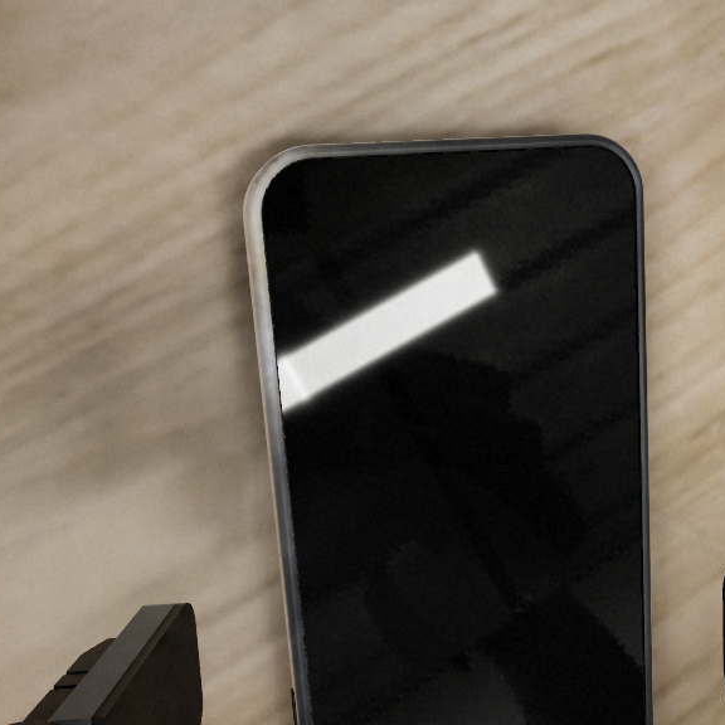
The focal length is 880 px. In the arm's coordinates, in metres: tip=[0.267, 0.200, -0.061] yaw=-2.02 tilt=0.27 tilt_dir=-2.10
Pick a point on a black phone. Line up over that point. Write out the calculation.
Black phone: pixel (530, 388)
Going straight down, the gripper lands at: (420, 566)
Gap right in the image ≈ 0.025 m
Gap up in the image ≈ 0.034 m
Image right, in the arm's axes = (cos(yaw), sin(yaw)) = (cos(-2.02), sin(-2.02)) = (-0.434, -0.901)
Image up, in the arm's axes = (-sin(yaw), cos(yaw)) = (0.901, -0.434)
Move = gap right * image right + gap up * image up = 0.025 * (-0.434, -0.901) + 0.034 * (0.901, -0.434) = (0.020, -0.037) m
Target = tip + move = (0.267, 0.200) + (0.020, -0.037) = (0.287, 0.163) m
Distance to move = sqrt(0.020^2 + (-0.037)^2) = 0.042 m
Lined up before moving (within 0.02 m)? 0.042 >= 0.02, so no
